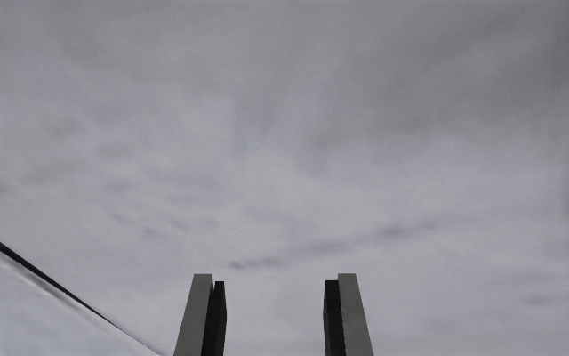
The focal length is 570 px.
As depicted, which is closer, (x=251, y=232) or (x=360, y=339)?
(x=360, y=339)

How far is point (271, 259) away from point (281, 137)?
60 mm

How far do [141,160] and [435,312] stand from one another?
0.391 ft

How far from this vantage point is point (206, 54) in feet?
0.438

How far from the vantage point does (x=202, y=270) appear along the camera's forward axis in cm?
21.0

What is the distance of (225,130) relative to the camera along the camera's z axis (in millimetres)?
152

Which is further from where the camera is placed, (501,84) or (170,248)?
(170,248)

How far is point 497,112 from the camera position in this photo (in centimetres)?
13.4

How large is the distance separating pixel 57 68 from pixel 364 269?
114 mm

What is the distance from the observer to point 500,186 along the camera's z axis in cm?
15.3

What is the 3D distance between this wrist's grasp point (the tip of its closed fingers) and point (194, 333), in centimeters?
2.4

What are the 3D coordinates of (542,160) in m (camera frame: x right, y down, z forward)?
(0.065, -0.004, 0.144)

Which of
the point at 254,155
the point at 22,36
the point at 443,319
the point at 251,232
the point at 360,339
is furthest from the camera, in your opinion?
the point at 443,319

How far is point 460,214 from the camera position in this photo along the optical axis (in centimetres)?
16.5

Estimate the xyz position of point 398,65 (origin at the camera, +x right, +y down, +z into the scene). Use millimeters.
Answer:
(26, -25, 129)

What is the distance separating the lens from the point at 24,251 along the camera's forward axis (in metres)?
0.221

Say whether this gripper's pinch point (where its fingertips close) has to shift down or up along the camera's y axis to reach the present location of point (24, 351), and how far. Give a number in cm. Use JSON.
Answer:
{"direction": "down", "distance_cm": 6.4}

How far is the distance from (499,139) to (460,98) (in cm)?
1.7

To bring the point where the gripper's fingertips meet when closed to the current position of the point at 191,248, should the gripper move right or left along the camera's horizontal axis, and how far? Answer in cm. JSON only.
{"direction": "left", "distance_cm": 3.0}

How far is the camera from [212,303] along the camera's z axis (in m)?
0.124

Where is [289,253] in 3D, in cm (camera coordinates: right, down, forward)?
(0.2, 2.5, 19.2)

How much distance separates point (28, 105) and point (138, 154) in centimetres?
3.2

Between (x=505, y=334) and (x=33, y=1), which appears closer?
(x=33, y=1)

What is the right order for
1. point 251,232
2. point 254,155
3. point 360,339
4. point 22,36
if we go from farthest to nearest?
1. point 251,232
2. point 254,155
3. point 22,36
4. point 360,339

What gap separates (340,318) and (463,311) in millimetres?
103

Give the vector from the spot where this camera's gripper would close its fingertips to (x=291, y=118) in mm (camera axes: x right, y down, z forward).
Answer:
(4, -43, 13)

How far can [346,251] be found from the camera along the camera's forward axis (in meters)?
0.187
